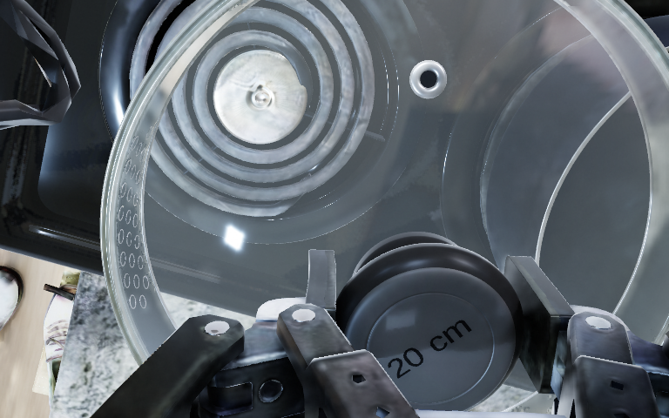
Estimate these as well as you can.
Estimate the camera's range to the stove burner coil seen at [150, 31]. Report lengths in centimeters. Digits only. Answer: 31.3
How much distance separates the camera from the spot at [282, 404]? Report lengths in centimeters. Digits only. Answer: 12.2
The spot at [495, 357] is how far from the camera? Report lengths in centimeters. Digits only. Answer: 14.7
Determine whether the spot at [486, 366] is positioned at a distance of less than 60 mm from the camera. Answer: No
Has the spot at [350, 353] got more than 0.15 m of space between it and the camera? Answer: No
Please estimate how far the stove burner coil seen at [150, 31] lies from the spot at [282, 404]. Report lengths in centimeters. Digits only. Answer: 25.4
